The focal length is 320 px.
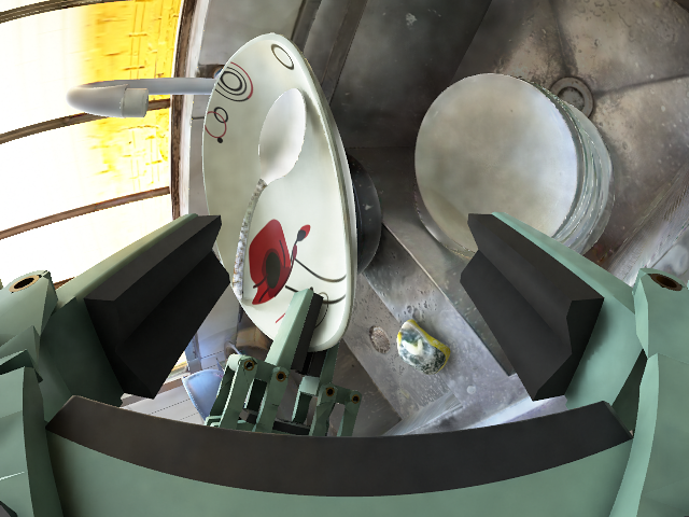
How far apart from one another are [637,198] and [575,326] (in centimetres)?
61.1

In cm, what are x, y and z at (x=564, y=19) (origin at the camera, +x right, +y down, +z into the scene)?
(41.5, -44.9, 39.4)

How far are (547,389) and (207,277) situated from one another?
84 mm

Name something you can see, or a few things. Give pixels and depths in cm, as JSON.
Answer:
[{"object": "white plate", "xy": [487, 170], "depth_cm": 43.8}, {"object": "tap spout", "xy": [90, 99], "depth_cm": 15.9}, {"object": "spoon", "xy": [286, 126], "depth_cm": 19.2}]

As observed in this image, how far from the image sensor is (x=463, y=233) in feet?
1.614

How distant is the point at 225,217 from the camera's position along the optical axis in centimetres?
29.0

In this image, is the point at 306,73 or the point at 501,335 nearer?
the point at 501,335

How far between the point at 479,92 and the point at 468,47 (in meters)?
0.283

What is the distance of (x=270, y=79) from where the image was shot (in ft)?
0.612

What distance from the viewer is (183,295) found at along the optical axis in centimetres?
7.0

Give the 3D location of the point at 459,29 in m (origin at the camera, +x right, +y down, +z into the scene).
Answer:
(0.230, -0.459, 0.511)

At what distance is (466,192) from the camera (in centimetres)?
47.7

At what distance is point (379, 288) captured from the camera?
1.769 feet

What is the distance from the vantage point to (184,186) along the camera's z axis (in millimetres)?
545

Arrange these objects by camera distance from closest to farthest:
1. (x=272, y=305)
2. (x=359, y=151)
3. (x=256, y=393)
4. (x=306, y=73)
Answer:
(x=306, y=73) → (x=256, y=393) → (x=272, y=305) → (x=359, y=151)

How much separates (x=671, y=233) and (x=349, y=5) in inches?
21.18

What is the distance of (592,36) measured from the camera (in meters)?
0.367

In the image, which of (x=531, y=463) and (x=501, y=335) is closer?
(x=531, y=463)
